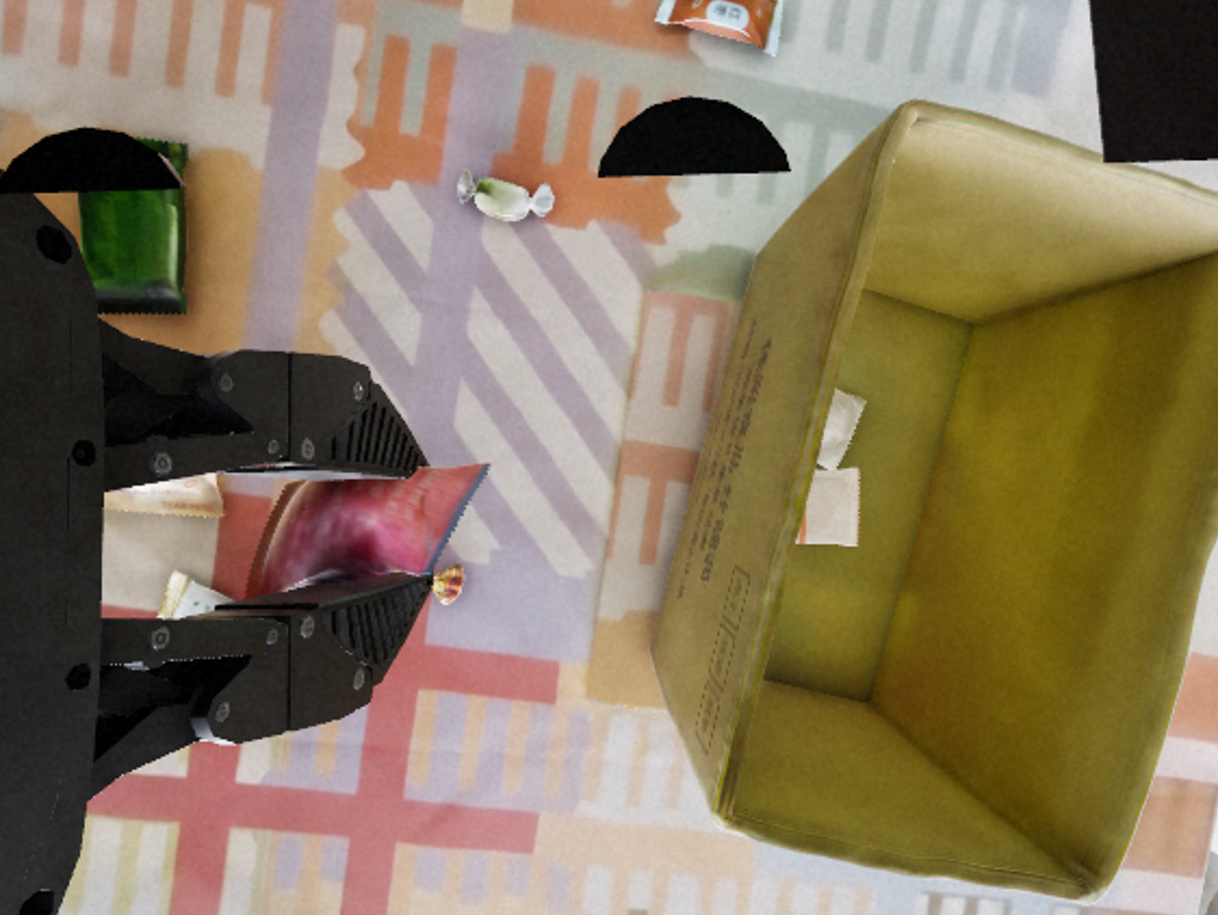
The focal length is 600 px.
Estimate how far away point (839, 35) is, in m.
0.331
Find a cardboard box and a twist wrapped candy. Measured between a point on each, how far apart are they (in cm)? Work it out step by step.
Cardboard box: at (861, 714), depth ~ 32.2 cm
Twist wrapped candy: at (519, 200), depth ~ 30.7 cm
Difference in the image plane ~ 32.7 cm
Depth difference = 32.2 - 30.7 = 1.5 cm
Distance = sqrt(difference in the image plane**2 + depth difference**2) = sqrt(32.7**2 + 1.5**2) = 32.7 cm
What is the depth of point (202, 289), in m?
0.308
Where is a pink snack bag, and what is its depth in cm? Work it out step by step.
Pixel: (347, 538)
Edges: (360, 479), (373, 576)
Span in pixels = sqrt((373 - 360)**2 + (576 - 479)**2) = 98 px
Real span ~ 2.8 cm
Distance from the camera = focal length * real span / span in pixels = 600 * 2.8 / 98 = 17.1 cm
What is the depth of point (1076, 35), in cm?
34.3
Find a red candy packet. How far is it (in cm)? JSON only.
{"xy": [742, 7], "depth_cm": 31.0}
